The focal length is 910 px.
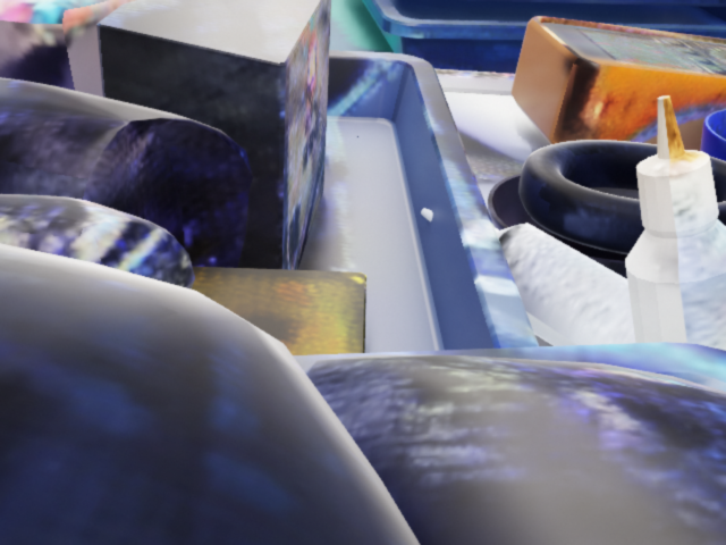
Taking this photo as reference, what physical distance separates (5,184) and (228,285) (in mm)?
74

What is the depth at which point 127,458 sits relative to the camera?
0.340 feet

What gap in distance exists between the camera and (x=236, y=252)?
0.311 m

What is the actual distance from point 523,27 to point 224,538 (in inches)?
21.48

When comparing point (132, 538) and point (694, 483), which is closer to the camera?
point (132, 538)

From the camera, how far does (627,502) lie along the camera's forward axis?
0.125 metres

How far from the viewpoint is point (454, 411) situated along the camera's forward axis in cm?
14.7

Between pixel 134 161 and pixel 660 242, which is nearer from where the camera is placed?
pixel 660 242

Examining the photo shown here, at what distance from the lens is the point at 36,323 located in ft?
0.410

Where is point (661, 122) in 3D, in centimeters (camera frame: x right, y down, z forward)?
(7.7, -3.9, 23.3)

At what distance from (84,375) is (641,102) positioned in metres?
0.375

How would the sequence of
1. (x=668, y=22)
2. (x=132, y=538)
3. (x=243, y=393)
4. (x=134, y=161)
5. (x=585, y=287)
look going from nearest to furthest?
1. (x=132, y=538)
2. (x=243, y=393)
3. (x=134, y=161)
4. (x=585, y=287)
5. (x=668, y=22)

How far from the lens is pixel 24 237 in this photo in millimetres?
187

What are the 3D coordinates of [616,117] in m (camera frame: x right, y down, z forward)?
(0.123, -0.075, 0.439)

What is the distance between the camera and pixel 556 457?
0.439 feet

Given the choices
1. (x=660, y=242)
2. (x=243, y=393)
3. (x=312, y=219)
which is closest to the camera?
(x=243, y=393)

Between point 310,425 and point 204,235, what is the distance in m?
0.182

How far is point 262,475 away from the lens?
110 millimetres

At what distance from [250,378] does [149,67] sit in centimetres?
18.7

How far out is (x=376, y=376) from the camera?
16.0 centimetres

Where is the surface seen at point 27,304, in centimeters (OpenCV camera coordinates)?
(-4.8, 0.5, 13.0)

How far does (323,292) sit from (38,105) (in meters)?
0.102

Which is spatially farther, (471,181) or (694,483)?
(471,181)
